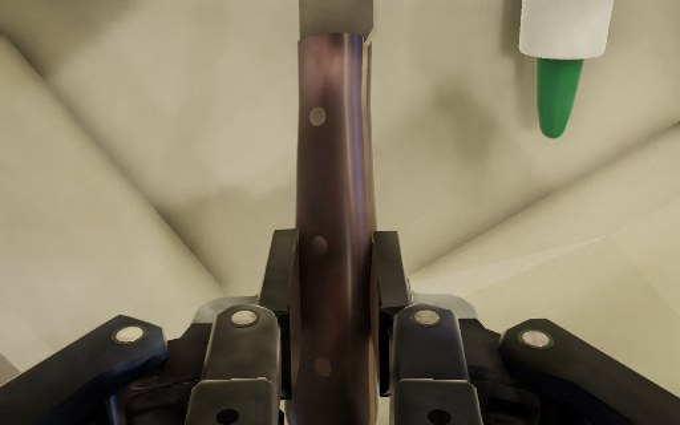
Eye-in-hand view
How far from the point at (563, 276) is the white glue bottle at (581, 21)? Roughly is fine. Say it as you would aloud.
eight centimetres
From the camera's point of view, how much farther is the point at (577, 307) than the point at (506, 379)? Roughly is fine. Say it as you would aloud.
nine centimetres
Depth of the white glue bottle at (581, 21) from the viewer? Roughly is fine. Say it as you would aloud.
nineteen centimetres
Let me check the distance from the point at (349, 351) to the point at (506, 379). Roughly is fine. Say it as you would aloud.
five centimetres
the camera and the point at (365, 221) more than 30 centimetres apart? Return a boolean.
false
